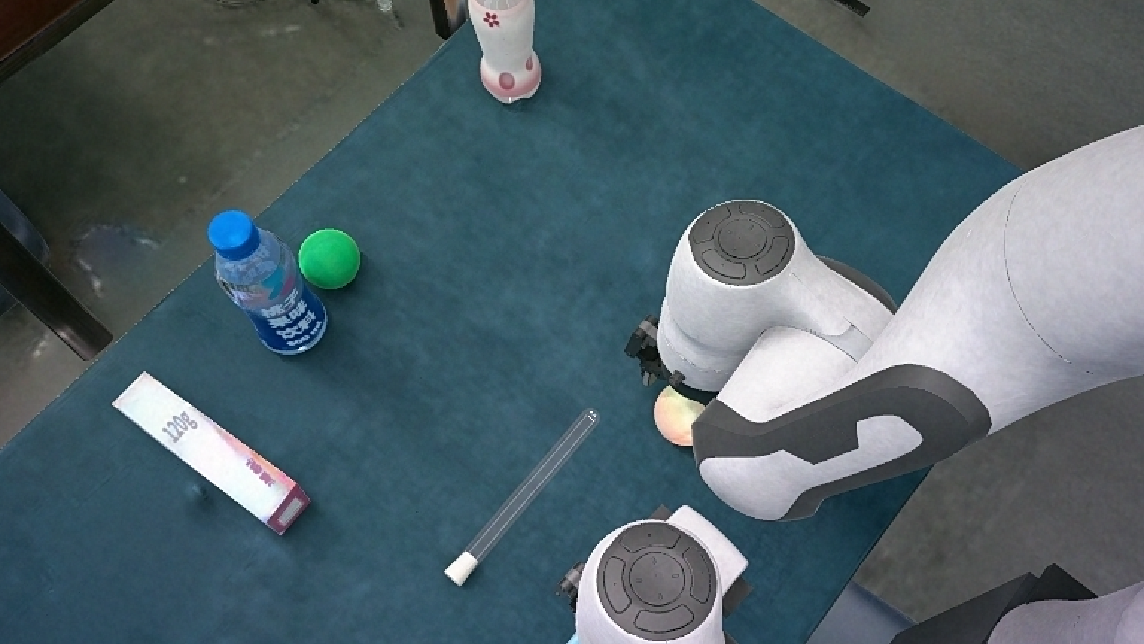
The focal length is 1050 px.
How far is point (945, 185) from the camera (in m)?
1.16
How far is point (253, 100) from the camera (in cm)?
210.1
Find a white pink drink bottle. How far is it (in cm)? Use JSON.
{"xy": [510, 63], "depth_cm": 113.0}
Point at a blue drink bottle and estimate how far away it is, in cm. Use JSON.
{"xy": [261, 294], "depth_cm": 94.4}
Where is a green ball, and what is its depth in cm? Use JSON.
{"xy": [334, 251], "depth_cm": 106.1}
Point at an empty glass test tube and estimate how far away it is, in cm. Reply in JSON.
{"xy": [547, 473], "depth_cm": 100.9}
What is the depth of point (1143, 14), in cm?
220.4
